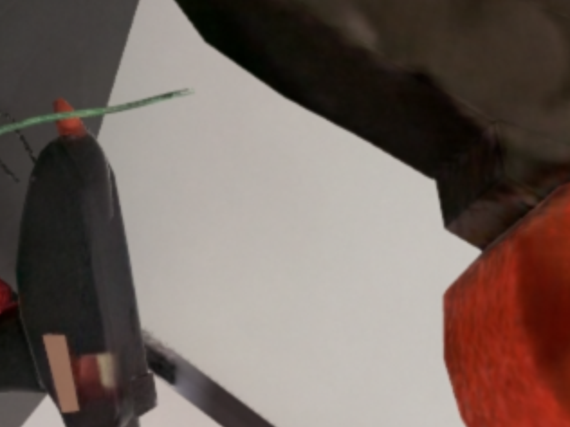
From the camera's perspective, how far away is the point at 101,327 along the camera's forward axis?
64.4cm

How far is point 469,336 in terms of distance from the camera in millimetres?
128

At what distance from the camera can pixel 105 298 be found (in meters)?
0.643

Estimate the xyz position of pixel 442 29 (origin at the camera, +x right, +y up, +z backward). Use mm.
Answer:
(15, 17, -133)

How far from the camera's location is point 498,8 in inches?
5.39

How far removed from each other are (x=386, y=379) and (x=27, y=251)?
0.231 m

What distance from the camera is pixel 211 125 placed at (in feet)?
2.514

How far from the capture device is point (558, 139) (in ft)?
0.437

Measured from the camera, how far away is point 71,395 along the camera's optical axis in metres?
0.660

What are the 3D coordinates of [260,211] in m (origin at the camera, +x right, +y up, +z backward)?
(-0.013, 0.001, -0.779)

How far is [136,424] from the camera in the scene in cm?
66.8

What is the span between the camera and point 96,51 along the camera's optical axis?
28.12 inches

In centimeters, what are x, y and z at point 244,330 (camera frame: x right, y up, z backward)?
(-2.3, -6.7, -83.3)
